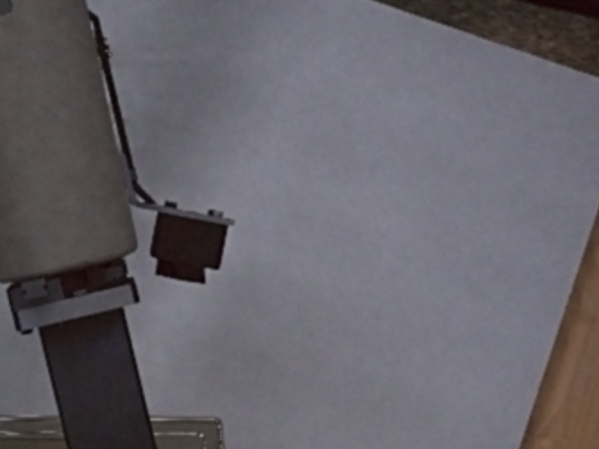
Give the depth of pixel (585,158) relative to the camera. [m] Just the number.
0.840
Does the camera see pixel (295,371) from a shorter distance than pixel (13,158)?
no
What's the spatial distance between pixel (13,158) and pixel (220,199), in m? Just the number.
0.392
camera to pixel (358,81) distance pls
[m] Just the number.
0.858
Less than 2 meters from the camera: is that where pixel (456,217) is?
yes
